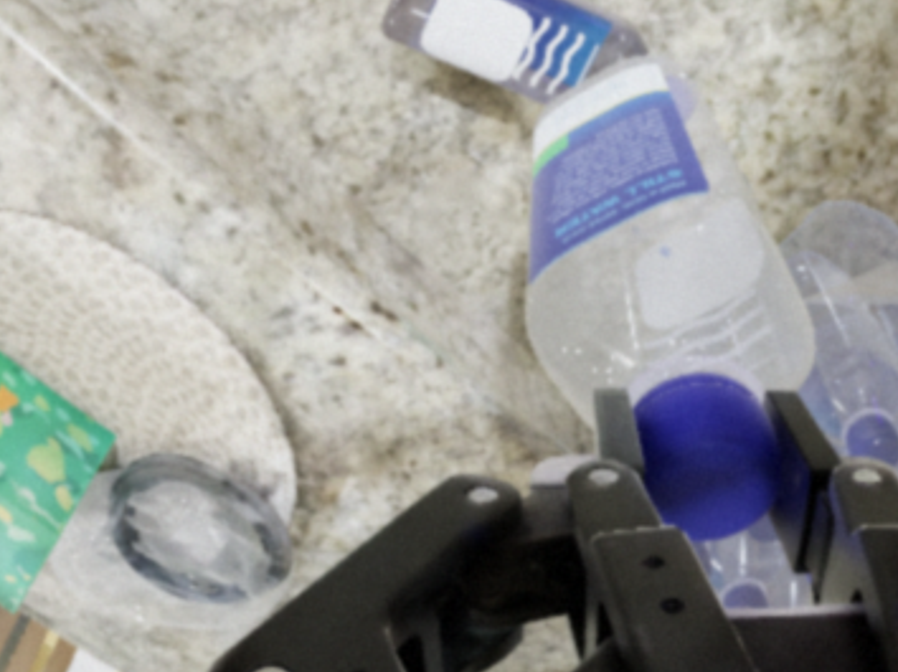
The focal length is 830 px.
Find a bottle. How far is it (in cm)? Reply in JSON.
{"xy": [688, 234], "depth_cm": 17.1}
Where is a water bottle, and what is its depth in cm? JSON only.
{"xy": [531, 39], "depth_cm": 41.1}
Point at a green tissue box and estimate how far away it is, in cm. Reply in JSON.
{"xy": [16, 450], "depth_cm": 43.0}
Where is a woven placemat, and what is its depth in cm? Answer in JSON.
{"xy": [46, 325], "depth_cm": 44.6}
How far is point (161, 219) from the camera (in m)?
0.411
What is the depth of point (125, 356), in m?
0.461
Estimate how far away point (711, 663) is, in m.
0.081
